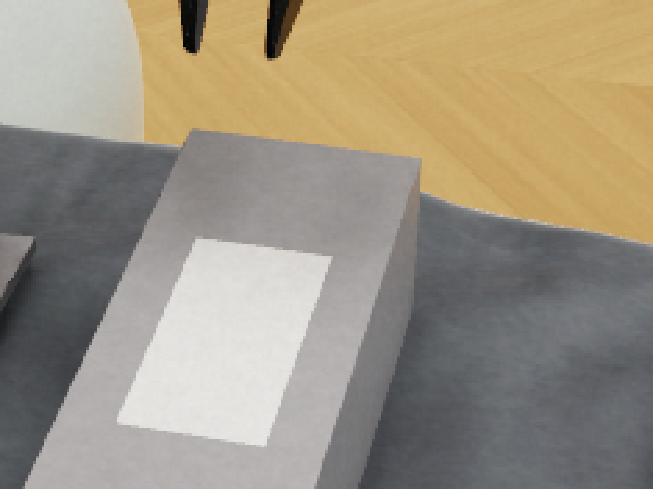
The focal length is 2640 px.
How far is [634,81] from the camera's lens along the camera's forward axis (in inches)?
70.87

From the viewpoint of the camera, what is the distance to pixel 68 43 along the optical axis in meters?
1.440

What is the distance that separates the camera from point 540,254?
2.917 feet

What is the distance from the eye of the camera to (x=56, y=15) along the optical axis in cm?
144.6

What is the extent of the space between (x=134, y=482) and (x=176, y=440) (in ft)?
0.066

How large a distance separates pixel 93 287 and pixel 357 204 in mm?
106

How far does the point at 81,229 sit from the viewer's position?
878 mm

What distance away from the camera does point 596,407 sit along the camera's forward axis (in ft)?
2.666

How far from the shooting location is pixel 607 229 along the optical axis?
1640 millimetres

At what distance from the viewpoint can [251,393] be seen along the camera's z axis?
0.706m

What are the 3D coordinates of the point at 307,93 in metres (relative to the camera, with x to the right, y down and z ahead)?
(-0.013, -0.103, 1.801)

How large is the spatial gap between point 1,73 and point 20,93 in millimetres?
14

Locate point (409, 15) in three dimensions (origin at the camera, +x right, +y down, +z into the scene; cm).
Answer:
(5.9, -16.4, 189.5)
